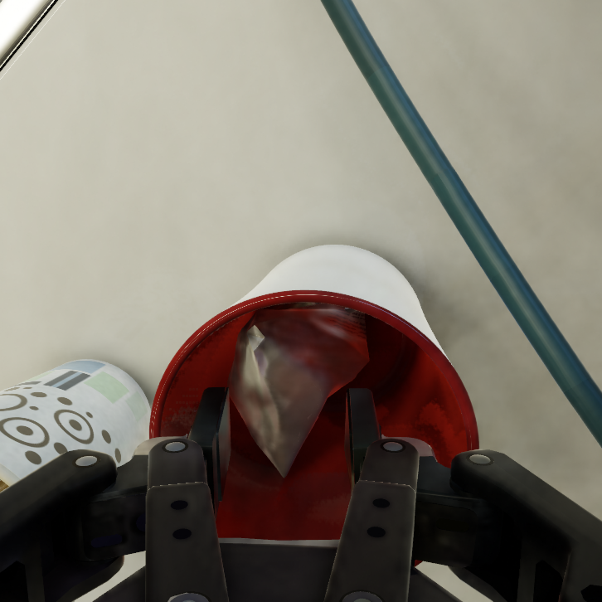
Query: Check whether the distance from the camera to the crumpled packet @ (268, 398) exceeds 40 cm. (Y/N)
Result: N
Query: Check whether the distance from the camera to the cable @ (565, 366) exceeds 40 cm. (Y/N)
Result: N
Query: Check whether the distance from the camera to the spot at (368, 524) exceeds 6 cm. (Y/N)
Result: Y
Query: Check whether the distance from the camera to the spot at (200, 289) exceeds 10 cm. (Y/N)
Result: Y
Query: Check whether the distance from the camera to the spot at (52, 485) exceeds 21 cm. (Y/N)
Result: N
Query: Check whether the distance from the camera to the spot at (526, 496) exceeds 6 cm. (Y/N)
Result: Y
